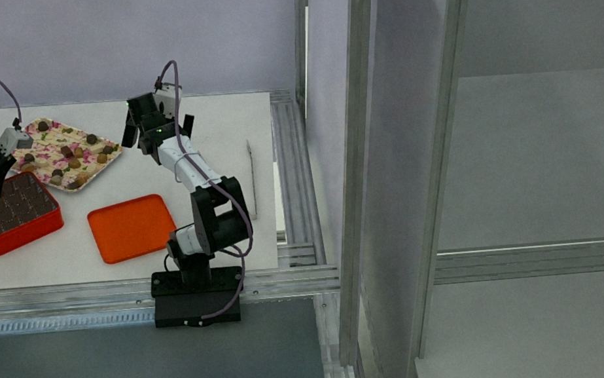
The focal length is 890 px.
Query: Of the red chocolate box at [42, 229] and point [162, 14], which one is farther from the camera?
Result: point [162, 14]
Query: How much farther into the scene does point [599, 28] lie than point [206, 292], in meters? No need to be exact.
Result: about 0.7 m
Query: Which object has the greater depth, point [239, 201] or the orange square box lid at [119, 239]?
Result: the orange square box lid at [119, 239]
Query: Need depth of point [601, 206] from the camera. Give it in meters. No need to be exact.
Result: about 2.2 m
